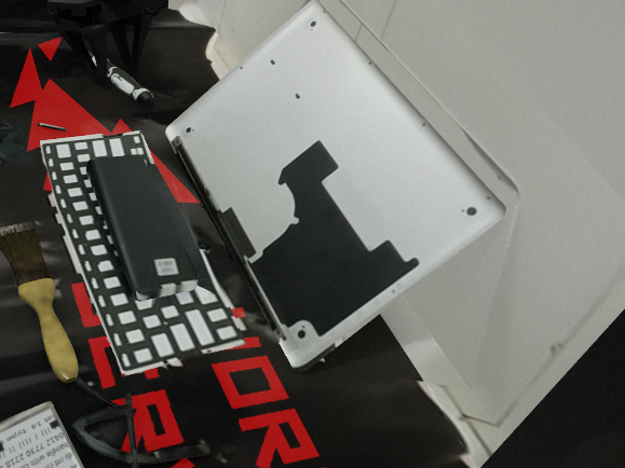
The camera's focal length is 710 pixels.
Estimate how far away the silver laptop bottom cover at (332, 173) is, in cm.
66.8
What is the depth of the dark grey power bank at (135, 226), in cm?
69.9
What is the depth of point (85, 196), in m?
0.698
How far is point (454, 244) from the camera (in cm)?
58.6
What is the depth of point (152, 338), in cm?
59.8
